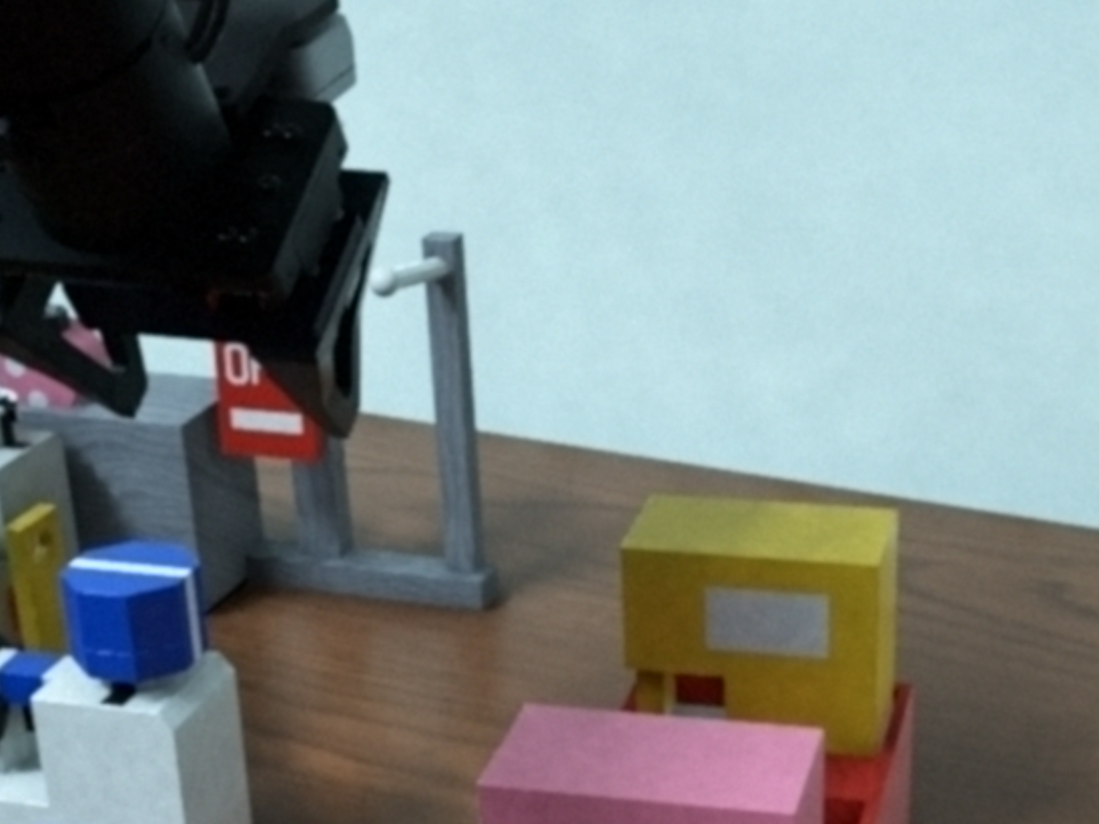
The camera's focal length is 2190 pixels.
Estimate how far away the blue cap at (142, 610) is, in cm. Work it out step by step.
Physical span ≈ 4.4 cm
Opposite edges: (66, 622), (204, 602)
Span in pixels = √((204 − 66)² + (622 − 602)²) = 139 px
Distance = focal length × physical span / span in pixels = 2190 × 4.4 / 139 = 69.3 cm
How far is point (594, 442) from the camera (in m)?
1.142
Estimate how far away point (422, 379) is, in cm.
117.4
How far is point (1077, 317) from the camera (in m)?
0.997
